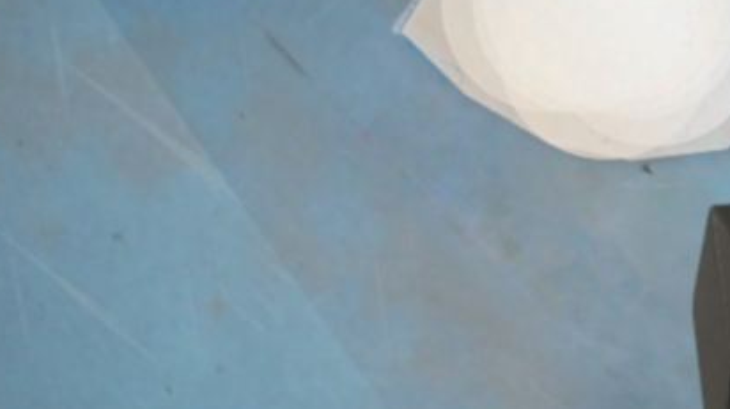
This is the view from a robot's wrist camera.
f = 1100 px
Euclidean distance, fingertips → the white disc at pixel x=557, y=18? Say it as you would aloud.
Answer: twenty-four centimetres
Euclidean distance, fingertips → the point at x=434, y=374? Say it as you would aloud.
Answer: twenty-nine centimetres
